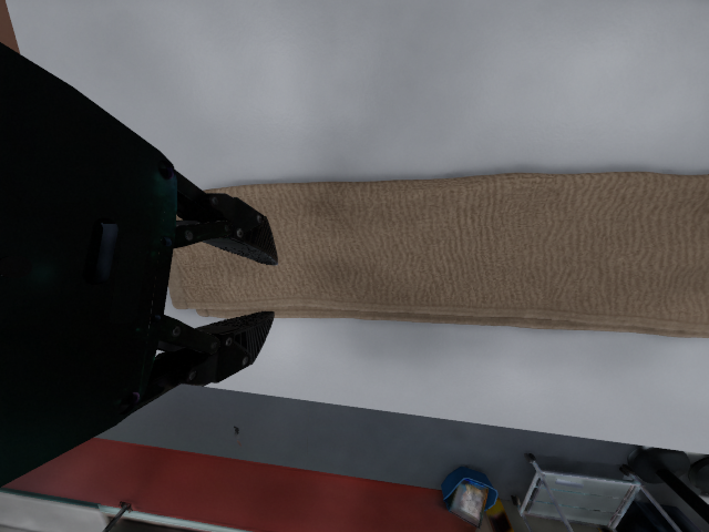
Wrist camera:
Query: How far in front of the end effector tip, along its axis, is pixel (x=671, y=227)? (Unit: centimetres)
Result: 4 centimetres
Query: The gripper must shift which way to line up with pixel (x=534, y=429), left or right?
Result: Right
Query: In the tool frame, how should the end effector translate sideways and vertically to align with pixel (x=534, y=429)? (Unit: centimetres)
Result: Right 31 centimetres, down 19 centimetres
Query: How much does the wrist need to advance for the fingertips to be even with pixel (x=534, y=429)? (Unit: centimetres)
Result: 16 centimetres
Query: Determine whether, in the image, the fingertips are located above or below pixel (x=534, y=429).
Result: Above
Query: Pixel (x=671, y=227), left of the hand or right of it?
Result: Right
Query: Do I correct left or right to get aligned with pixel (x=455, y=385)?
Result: Right
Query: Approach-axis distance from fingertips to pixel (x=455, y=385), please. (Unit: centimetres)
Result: 13 centimetres
